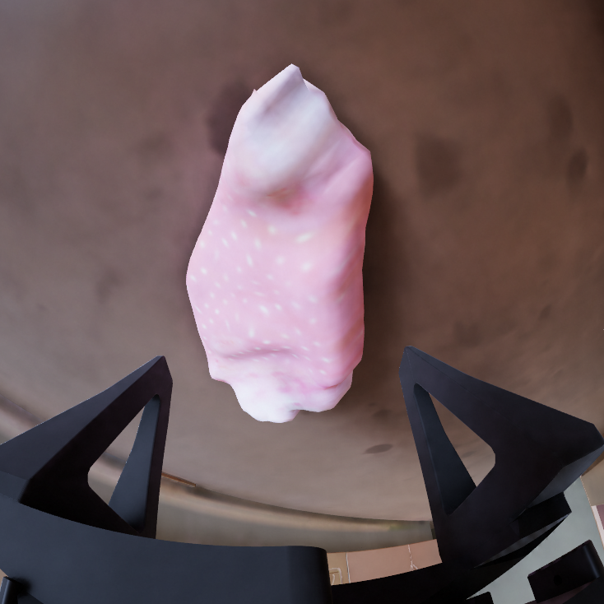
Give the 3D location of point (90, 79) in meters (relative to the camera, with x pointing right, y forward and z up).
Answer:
(-0.086, 0.087, 0.091)

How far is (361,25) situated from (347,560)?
802 millimetres

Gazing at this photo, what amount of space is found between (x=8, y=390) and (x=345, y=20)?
41.8cm

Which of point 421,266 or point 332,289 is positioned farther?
point 421,266

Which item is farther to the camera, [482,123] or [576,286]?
[576,286]

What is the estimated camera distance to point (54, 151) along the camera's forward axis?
0.342 ft

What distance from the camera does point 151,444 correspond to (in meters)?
0.090

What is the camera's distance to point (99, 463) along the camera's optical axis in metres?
0.310

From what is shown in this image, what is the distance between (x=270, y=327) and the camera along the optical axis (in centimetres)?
14.0

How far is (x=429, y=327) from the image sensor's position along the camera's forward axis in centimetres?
20.1

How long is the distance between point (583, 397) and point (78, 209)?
2.134 ft

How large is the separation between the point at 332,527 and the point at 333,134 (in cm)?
76.7

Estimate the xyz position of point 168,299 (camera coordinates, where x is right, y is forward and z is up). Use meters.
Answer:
(-0.075, 0.168, 0.002)

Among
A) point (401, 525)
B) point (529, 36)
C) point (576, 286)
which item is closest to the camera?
point (529, 36)

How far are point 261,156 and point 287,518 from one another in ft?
2.083

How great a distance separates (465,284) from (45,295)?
26.5 cm

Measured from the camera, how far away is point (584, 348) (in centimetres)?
25.5

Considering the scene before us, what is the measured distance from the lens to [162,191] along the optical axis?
0.127 metres

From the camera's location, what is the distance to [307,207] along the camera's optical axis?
103mm

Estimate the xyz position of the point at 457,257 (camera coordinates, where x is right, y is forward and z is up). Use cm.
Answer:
(8.8, 16.4, 2.5)

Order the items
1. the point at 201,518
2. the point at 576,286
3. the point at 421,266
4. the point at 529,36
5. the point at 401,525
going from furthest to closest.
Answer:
the point at 401,525 > the point at 201,518 > the point at 576,286 > the point at 421,266 > the point at 529,36

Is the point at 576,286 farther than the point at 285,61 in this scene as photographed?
Yes

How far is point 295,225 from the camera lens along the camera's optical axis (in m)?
0.109
